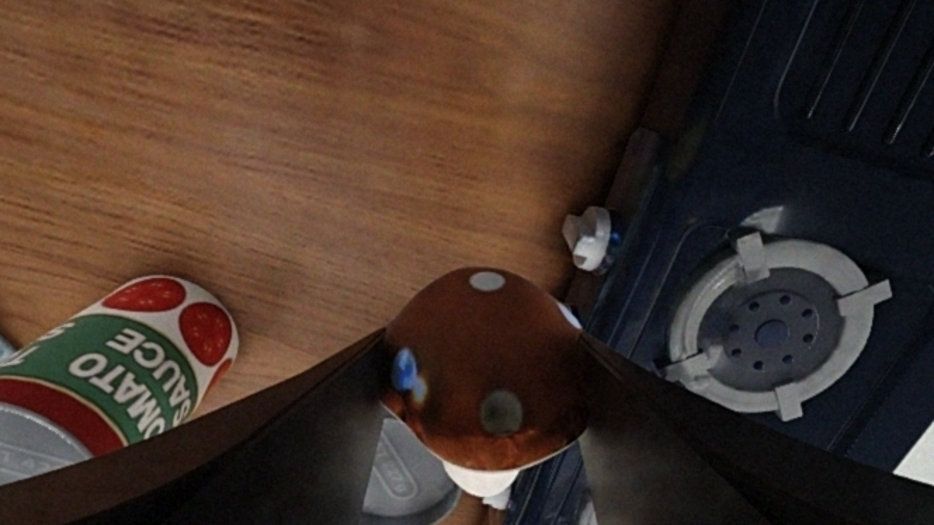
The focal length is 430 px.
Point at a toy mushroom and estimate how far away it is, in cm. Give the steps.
Position in the image: (469, 355)
Endpoints: (416, 294), (563, 450)
Apparent size = √((563 - 416)² + (450 - 294)²) = 214 px
Actual size ≈ 4.3 cm
Depth = focal length × actual size / apparent size = 430 × 4.3 / 214 = 8.6 cm
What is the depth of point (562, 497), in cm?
19.8
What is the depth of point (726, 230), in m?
0.162
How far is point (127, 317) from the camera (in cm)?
17.9
